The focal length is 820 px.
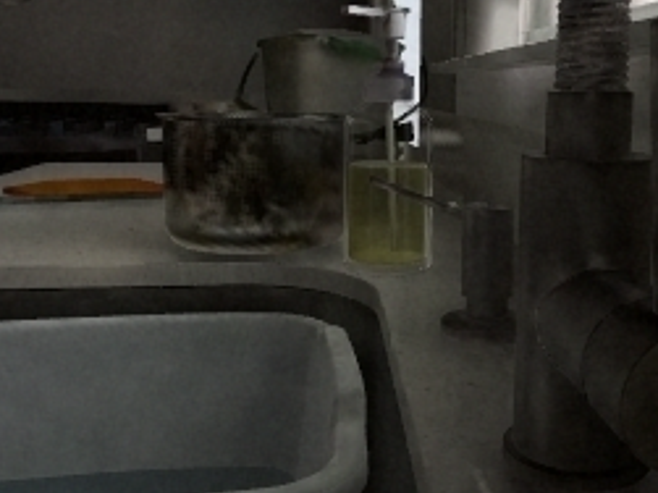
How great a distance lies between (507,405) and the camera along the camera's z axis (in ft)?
1.186

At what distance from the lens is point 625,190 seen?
0.265 meters

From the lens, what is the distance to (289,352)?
0.632 meters

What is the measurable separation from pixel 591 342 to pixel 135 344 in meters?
0.462

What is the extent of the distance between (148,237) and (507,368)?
449 mm

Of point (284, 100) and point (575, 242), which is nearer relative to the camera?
point (575, 242)

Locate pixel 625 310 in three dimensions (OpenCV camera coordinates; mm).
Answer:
(86, 19, 231)

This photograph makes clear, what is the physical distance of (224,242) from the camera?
670mm

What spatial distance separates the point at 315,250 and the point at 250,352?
0.112m

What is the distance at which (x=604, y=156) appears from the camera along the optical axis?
270 millimetres

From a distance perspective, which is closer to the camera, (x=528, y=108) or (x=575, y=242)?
(x=575, y=242)

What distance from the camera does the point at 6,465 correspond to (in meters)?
0.640

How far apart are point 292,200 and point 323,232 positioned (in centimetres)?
4.2

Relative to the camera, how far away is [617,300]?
0.240 meters

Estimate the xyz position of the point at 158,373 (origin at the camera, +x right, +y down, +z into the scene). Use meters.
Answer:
(-0.123, 0.093, 0.642)

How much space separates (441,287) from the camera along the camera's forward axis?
574 mm

